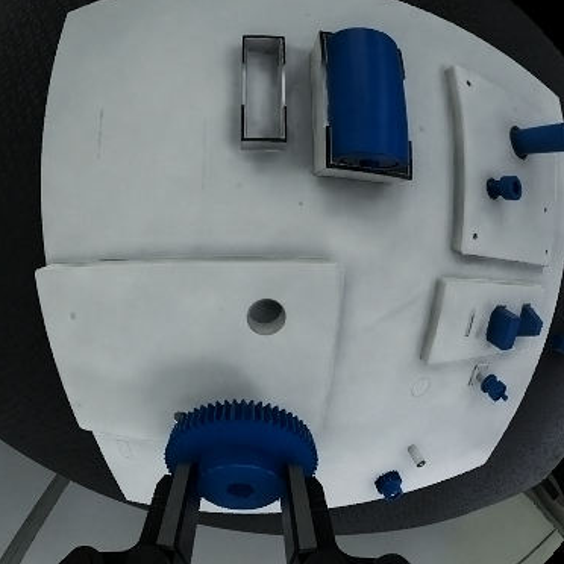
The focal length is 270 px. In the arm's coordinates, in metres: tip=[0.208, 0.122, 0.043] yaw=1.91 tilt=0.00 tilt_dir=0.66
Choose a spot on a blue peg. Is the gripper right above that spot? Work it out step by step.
Blue peg: at (519, 149)
Going straight down, the gripper lands at: (242, 410)
Gap right in the picture: about 0.167 m
Gap up in the picture: about 0.153 m
Picture right, in the arm's axes = (cos(yaw), sin(yaw)) = (cos(1.91), sin(1.91)) = (-0.333, 0.943)
Picture up, in the arm's axes = (-sin(yaw), cos(yaw)) = (-0.943, -0.333)
Move = gap right * picture right + gap up * picture up = 0.167 * (-0.333, 0.943) + 0.153 * (-0.943, -0.333) = (-0.200, 0.107) m
Goal = tip + move = (0.208, 0.122) + (-0.200, 0.107) = (0.008, 0.229) m
Length of the move = sqrt((-0.200)^2 + 0.107^2) = 0.227 m
Lined up (within 0.02 m)? 0.227 >= 0.02, so no
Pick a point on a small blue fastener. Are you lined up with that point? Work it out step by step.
Small blue fastener: at (504, 190)
Going straight down, the gripper lands at: (242, 410)
Gap right in the picture: about 0.133 m
Gap up in the picture: about 0.121 m
Picture right, in the arm's axes = (cos(yaw), sin(yaw)) = (cos(1.91), sin(1.91)) = (-0.333, 0.943)
Picture up, in the arm's axes = (-sin(yaw), cos(yaw)) = (-0.943, -0.333)
Move = gap right * picture right + gap up * picture up = 0.133 * (-0.333, 0.943) + 0.121 * (-0.943, -0.333) = (-0.158, 0.085) m
Goal = tip + move = (0.208, 0.122) + (-0.158, 0.085) = (0.050, 0.207) m
Length of the move = sqrt((-0.158)^2 + 0.085^2) = 0.179 m
Lined up (within 0.02 m)? 0.179 >= 0.02, so no
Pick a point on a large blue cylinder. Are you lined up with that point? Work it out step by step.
Large blue cylinder: at (366, 117)
Going straight down, the gripper lands at: (242, 410)
Gap right in the picture: about 0.045 m
Gap up in the picture: about 0.133 m
Picture right, in the arm's axes = (cos(yaw), sin(yaw)) = (cos(1.91), sin(1.91)) = (-0.333, 0.943)
Picture up, in the arm's axes = (-sin(yaw), cos(yaw)) = (-0.943, -0.333)
Move = gap right * picture right + gap up * picture up = 0.045 * (-0.333, 0.943) + 0.133 * (-0.943, -0.333) = (-0.140, -0.002) m
Goal = tip + move = (0.208, 0.122) + (-0.140, -0.002) = (0.068, 0.120) m
Length of the move = sqrt((-0.140)^2 + (-0.002)^2) = 0.140 m
Lined up (within 0.02 m)? 0.140 >= 0.02, so no
